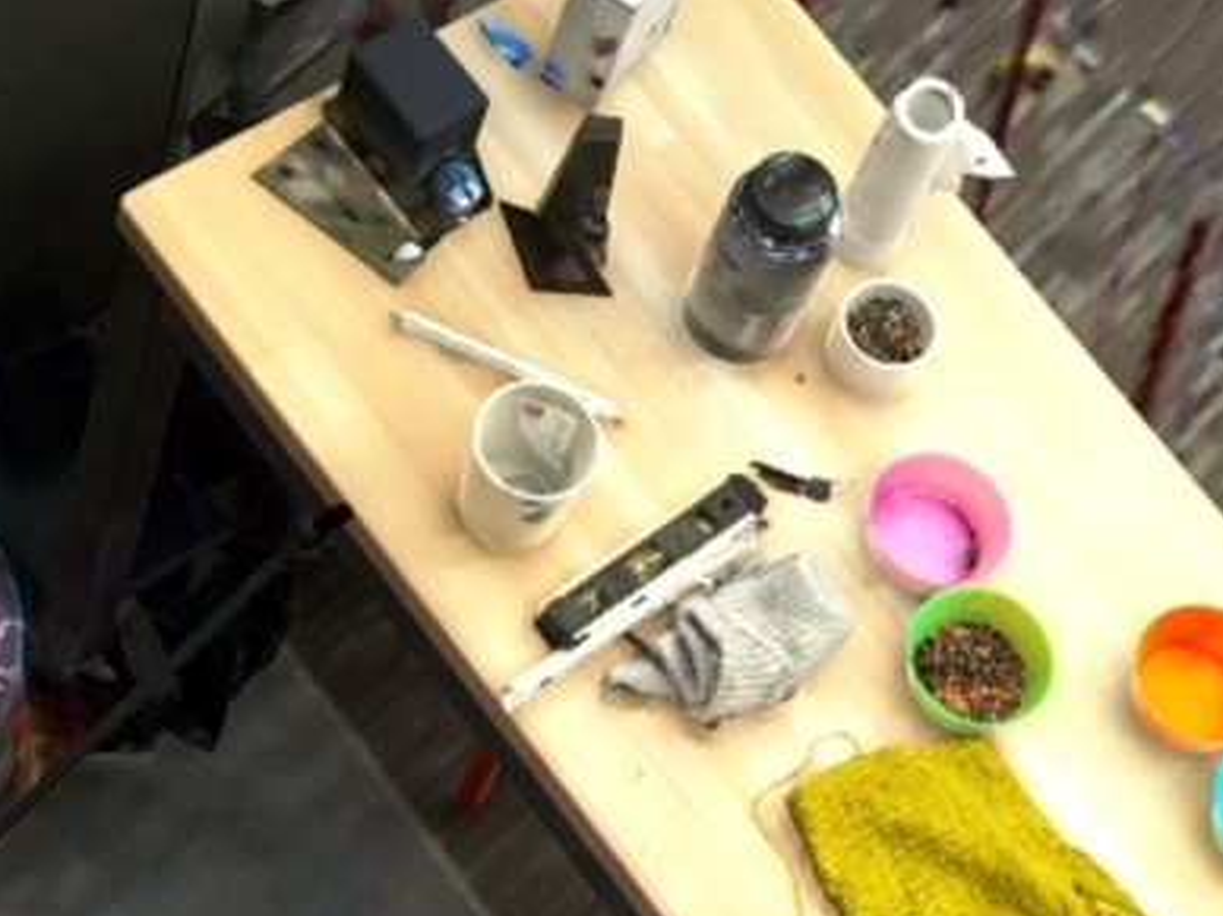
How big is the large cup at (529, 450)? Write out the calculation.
Actual size ≈ 13.7 cm
Endpoints: (473, 530), (572, 391)
Apparent size = √((572 - 473)² + (530 - 391)²) = 171 px
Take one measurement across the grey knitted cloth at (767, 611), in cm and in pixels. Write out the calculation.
Actual size ≈ 15.4 cm
Endpoints: (676, 703), (818, 562)
Apparent size = √((818 - 676)² + (703 - 562)²) = 200 px
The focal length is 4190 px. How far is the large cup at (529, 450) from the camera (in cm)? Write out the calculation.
Distance from the camera = focal length × actual size / apparent size = 4190 × 13.7 / 171 = 335.7 cm
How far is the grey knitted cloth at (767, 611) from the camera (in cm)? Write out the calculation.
Distance from the camera = focal length × actual size / apparent size = 4190 × 15.4 / 200 = 322.6 cm
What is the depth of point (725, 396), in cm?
333.0
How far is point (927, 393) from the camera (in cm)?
336.7
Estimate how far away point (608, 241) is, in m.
3.36
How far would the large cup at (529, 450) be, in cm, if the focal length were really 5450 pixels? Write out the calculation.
Distance from the camera = focal length × actual size / apparent size = 5450 × 13.7 / 171 = 436.6 cm
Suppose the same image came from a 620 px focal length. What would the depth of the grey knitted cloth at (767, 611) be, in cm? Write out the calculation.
Distance from the camera = focal length × actual size / apparent size = 620 × 15.4 / 200 = 47.7 cm
